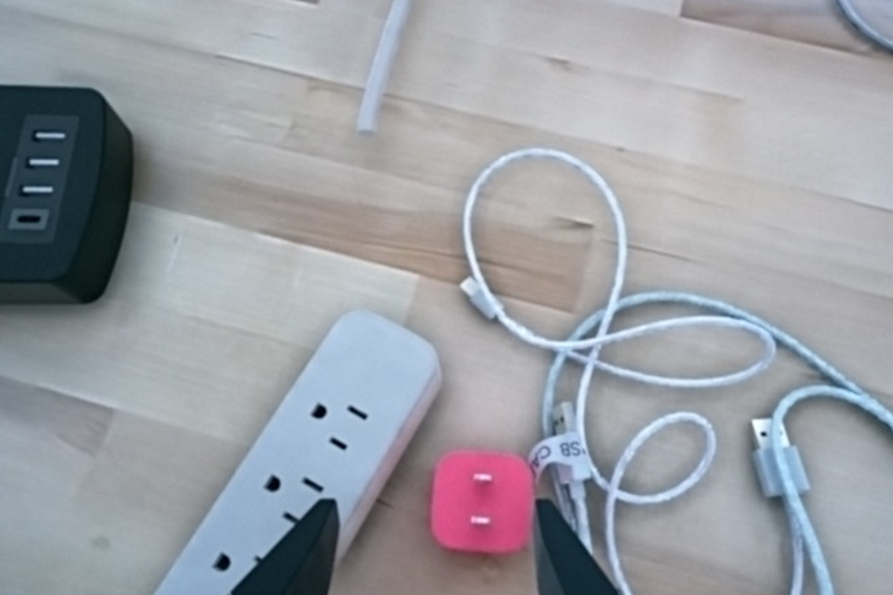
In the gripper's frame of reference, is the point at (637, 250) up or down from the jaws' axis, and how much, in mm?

The up/down move of the end effector in its own frame that lines it up with the point at (637, 250) is 21 millimeters up.

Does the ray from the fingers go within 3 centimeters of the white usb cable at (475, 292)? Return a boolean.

True

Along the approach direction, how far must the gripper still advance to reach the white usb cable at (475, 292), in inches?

Approx. 4.7 inches.

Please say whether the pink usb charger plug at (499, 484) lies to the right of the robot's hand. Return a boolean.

True

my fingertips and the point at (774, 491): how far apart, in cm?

Close to 14.6 centimeters.

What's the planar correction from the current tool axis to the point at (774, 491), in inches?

It's 4.9 inches right and 1.8 inches down in the gripper's frame.

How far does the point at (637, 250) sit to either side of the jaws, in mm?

Around 86 millimeters right.

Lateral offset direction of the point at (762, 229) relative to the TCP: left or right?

I'm going with right.

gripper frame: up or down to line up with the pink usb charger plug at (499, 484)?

You'd move down.

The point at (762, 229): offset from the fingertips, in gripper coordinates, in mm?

In the end effector's own frame, reaching the point at (762, 229) takes a move of 146 millimeters right, 29 millimeters up and 151 millimeters forward.

